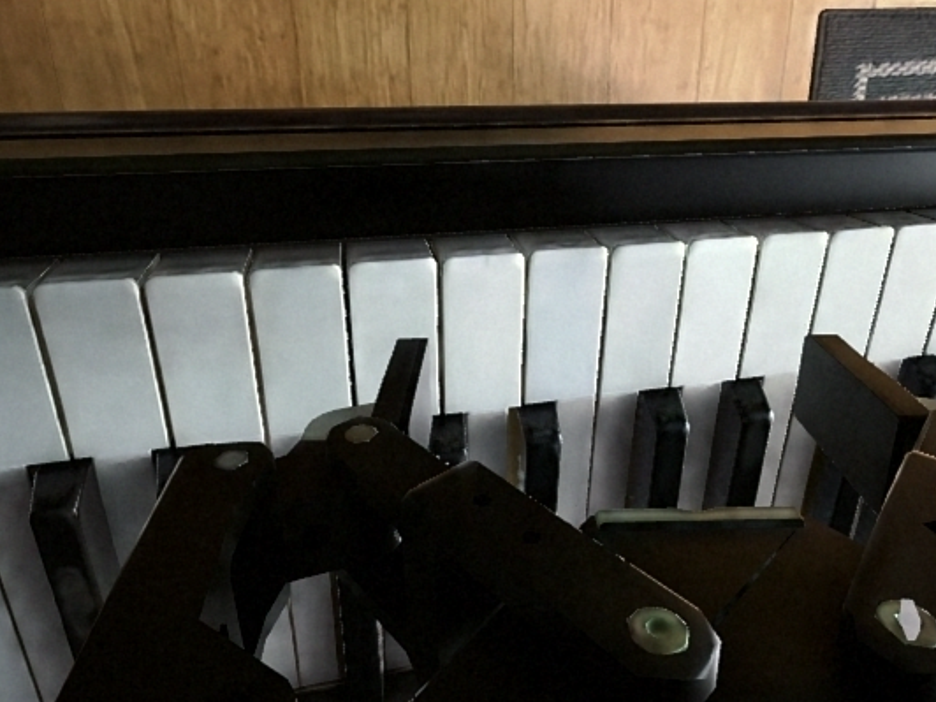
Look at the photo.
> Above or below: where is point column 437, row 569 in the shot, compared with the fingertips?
below
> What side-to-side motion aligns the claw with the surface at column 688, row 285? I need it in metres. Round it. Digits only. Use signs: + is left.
-0.03
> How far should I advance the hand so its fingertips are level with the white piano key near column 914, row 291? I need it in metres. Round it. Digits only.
0.05
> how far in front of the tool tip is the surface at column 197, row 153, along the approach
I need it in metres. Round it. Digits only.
0.03
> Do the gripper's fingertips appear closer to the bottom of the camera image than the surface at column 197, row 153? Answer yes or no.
yes
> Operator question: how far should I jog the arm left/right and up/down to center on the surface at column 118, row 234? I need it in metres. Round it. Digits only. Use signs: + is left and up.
(0.12, 0.03)
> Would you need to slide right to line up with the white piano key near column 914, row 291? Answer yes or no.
yes
